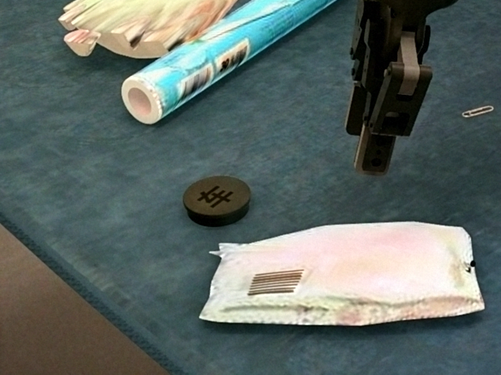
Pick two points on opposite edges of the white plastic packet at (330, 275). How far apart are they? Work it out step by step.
Real size ≈ 18.3 cm
Edge pixels: (211, 280), (474, 269)
Size in the image = √((474 − 211)² + (280 − 269)²) = 263 px
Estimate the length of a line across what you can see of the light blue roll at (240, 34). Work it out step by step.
Real size ≈ 4.4 cm
Edge pixels: (227, 15), (254, 55)
Size in the image = √((254 − 227)² + (55 − 15)²) = 48 px
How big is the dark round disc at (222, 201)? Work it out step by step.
Real size ≈ 5.2 cm
Edge pixels: (182, 201), (249, 201)
Size in the image = 249 − 182 = 67 px
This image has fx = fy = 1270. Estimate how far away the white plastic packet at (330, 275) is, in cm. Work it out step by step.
Depth = focal length × real size / size in the image = 1270 × 18.3 / 263 = 88.4 cm
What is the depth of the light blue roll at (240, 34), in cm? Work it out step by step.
Depth = focal length × real size / size in the image = 1270 × 4.4 / 48 = 116.4 cm
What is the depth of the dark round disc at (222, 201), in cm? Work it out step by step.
Depth = focal length × real size / size in the image = 1270 × 5.2 / 67 = 98.6 cm
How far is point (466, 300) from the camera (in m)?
0.84
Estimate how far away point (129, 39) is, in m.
1.15
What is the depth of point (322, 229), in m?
0.93
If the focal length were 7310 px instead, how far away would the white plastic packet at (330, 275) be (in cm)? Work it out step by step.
Depth = focal length × real size / size in the image = 7310 × 18.3 / 263 = 508.6 cm
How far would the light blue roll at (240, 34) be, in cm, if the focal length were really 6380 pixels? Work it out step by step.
Depth = focal length × real size / size in the image = 6380 × 4.4 / 48 = 584.8 cm
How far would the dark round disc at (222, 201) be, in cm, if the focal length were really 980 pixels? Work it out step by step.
Depth = focal length × real size / size in the image = 980 × 5.2 / 67 = 76.1 cm
